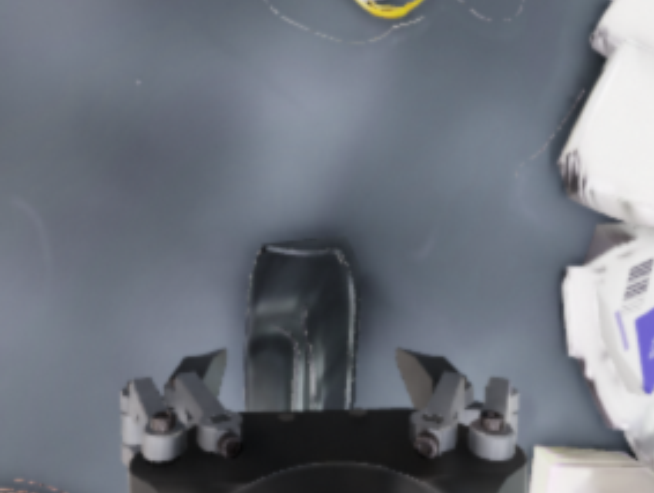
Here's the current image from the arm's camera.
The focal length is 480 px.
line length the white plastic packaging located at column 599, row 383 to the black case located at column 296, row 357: 16.6 cm
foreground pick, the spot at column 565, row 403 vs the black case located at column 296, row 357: The black case located at column 296, row 357
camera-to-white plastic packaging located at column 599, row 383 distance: 27.6 cm
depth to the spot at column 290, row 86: 24.3 cm
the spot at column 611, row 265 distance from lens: 26.3 cm
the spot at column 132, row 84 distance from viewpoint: 23.6 cm
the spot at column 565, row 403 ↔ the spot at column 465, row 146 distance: 15.7 cm
